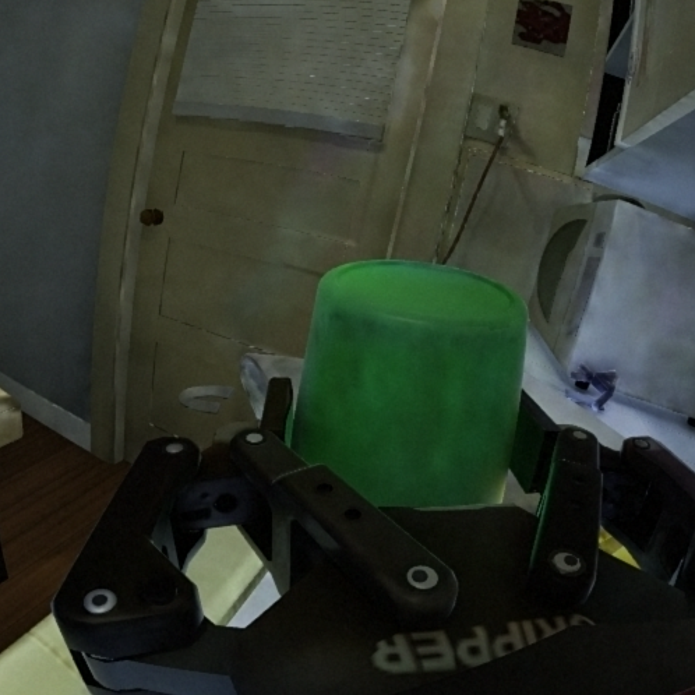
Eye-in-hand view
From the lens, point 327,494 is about 3.4 in away.
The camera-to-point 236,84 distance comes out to 46.9 in.
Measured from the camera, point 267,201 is 50.6 in away.
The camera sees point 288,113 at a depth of 45.8 in.
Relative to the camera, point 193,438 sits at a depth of 61.2 in.
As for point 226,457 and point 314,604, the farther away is point 226,457.
